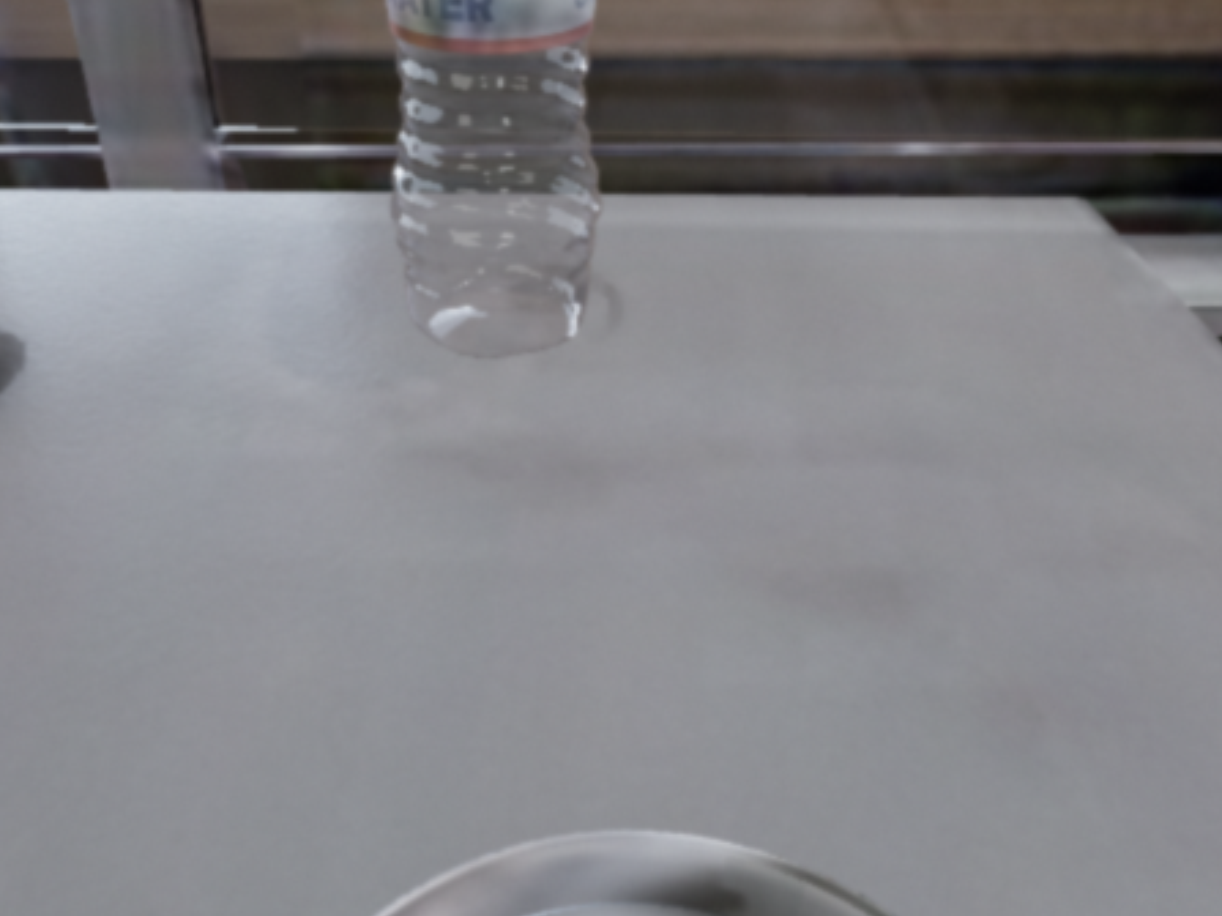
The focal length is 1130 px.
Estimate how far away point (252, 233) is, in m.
0.465
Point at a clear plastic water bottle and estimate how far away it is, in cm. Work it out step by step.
Pixel: (515, 146)
Edges: (390, 30), (592, 30)
Apparent size = 592 − 390 = 202 px
Real size ≈ 5.9 cm
Distance = focal length × real size ÷ apparent size = 1130 × 5.9 ÷ 202 = 33.0 cm
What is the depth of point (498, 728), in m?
0.253
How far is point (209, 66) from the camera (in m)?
0.511
